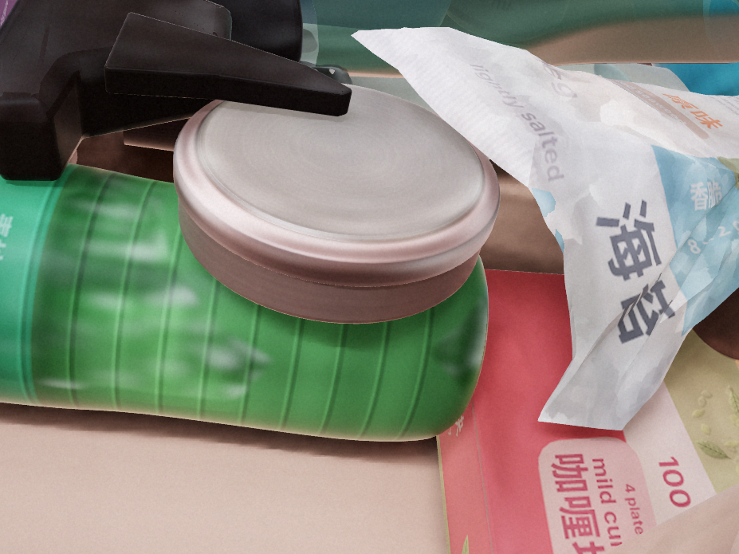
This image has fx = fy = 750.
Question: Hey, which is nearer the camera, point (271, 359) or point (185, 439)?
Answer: point (271, 359)

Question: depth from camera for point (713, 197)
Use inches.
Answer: 7.4

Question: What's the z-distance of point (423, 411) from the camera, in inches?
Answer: 6.9

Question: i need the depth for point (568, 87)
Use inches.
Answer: 7.3

